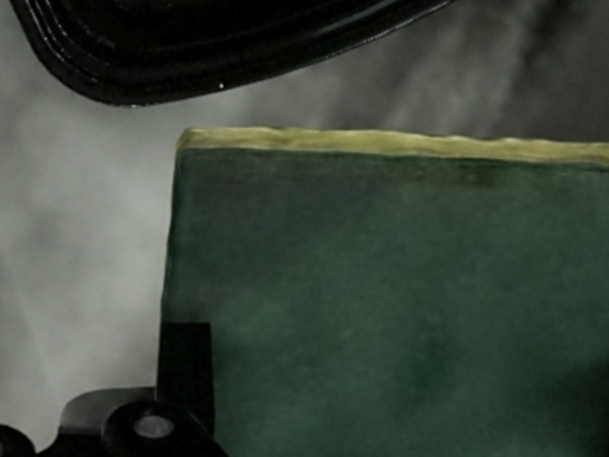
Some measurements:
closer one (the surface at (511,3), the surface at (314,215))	the surface at (314,215)
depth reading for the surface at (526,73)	36.2 cm
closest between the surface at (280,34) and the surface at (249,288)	the surface at (249,288)
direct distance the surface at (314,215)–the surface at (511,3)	23.9 cm
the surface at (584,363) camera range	15.9 cm
